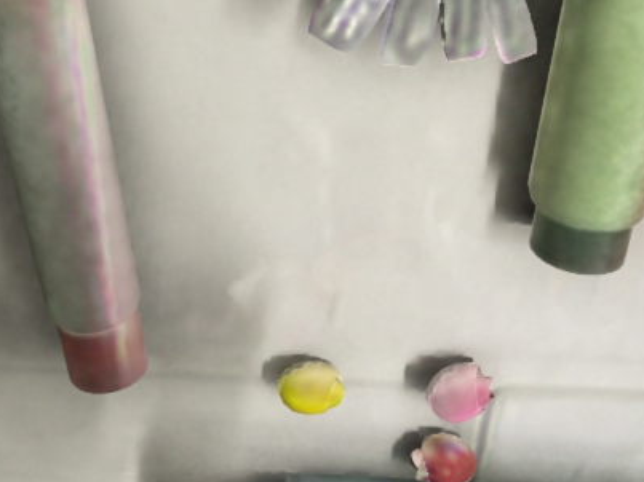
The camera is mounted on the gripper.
distance from the small red ball near (448, 450) to the pink bead near (467, 391) is roughly 0.6 inches
distance from point (584, 193) to the pinkish-grey tube near (10, 2) is roughly 2.8 inches
distance from point (50, 229) to point (50, 197) is roughly 0.2 inches
distance from point (417, 460) to point (32, 168) is roughly 3.1 inches
distance from point (624, 31) to point (128, 379) is roughly 3.2 inches
